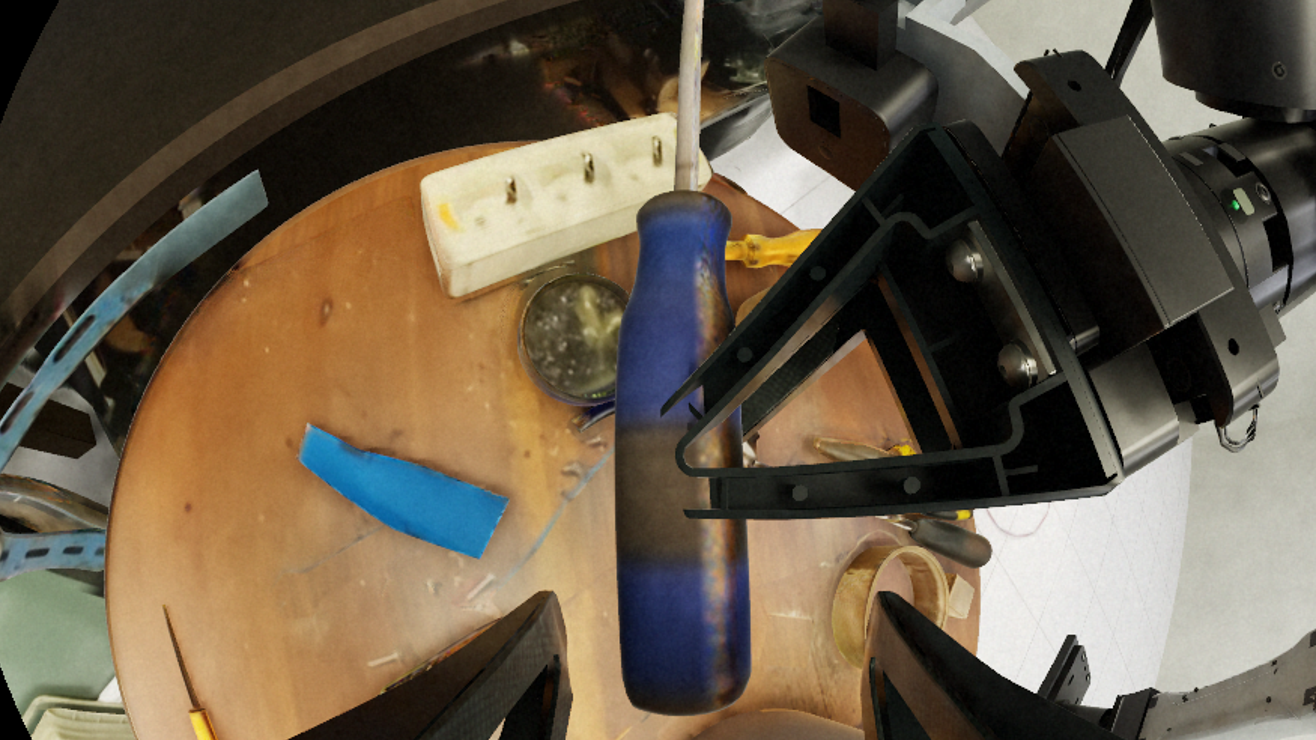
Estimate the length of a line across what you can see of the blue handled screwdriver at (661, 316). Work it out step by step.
Actual span: about 2.3 cm
Endpoints: (621, 318), (733, 314)
Span in the image = sqrt((733 - 621)^2 + (318 - 314)^2) = 112 px
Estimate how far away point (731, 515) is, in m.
0.091
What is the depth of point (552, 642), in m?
0.083
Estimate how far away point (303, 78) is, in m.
0.175
